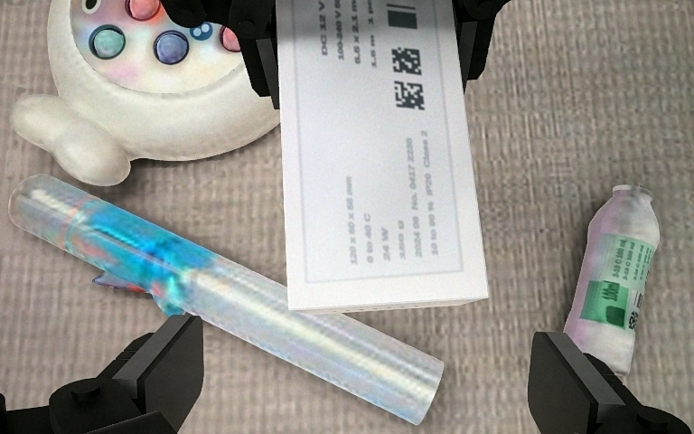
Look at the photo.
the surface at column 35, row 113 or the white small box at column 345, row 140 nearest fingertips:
the white small box at column 345, row 140
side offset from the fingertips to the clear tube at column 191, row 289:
left 112 mm
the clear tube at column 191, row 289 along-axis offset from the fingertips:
190 mm
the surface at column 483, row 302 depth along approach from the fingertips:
228 mm
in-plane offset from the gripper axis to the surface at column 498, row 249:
right 90 mm, then down 36 mm
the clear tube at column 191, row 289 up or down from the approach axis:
down
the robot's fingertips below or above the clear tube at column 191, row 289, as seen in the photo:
below
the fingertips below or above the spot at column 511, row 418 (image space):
above
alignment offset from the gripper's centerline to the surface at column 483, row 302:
right 79 mm, then down 70 mm
